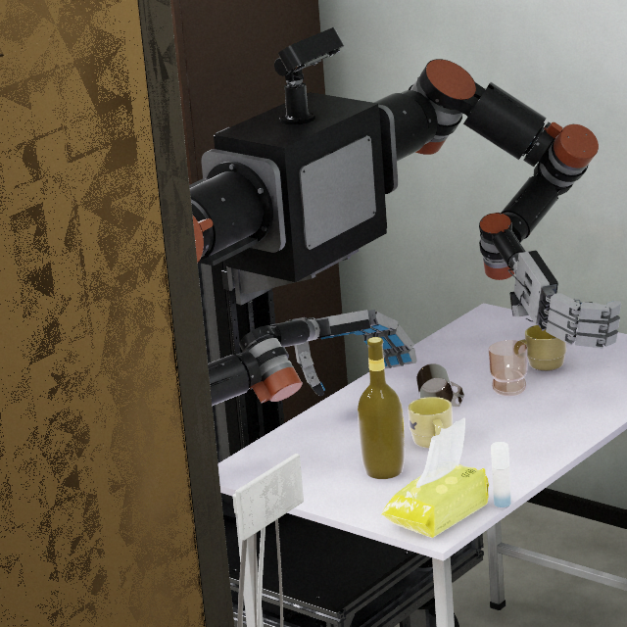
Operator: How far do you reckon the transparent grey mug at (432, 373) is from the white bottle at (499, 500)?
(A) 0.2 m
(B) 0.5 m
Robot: (B)
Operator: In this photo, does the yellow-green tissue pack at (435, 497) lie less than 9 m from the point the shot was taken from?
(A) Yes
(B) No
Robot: (A)
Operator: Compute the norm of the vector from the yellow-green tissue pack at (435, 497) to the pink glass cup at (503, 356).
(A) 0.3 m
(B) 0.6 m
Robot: (B)
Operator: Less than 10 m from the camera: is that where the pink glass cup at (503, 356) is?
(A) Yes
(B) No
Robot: (A)
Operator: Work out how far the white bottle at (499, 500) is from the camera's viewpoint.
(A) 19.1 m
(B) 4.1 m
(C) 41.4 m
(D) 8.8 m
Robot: (B)
